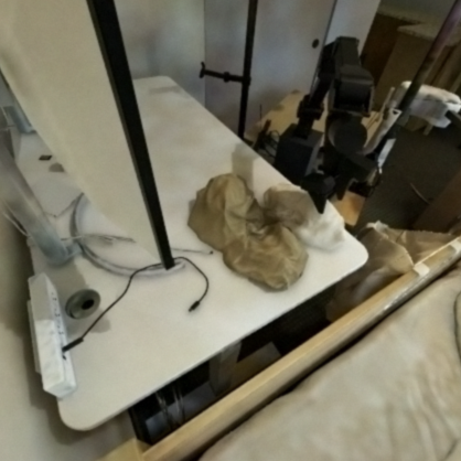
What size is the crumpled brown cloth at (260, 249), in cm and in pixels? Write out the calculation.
Real size ≈ 34.2 cm
Endpoints: (202, 188), (294, 284)
Size in the image = √((294 - 202)² + (284 - 188)²) = 133 px
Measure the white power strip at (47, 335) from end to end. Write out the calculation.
Real size ≈ 22.3 cm
Endpoints: (35, 275), (61, 398)
Size in the image = √((61 - 35)² + (398 - 275)²) = 126 px
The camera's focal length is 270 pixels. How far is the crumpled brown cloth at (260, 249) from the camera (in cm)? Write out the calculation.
Distance from the camera = focal length × real size / size in the image = 270 × 34.2 / 133 = 69.4 cm
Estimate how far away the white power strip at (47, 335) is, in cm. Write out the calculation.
Distance from the camera = focal length × real size / size in the image = 270 × 22.3 / 126 = 47.8 cm
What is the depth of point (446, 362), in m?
0.83
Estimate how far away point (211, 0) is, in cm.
145.2
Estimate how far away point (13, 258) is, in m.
0.61
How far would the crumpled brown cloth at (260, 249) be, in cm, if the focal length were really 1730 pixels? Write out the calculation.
Distance from the camera = focal length × real size / size in the image = 1730 × 34.2 / 133 = 444.9 cm
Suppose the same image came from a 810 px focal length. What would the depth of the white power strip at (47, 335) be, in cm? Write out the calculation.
Distance from the camera = focal length × real size / size in the image = 810 × 22.3 / 126 = 143.4 cm
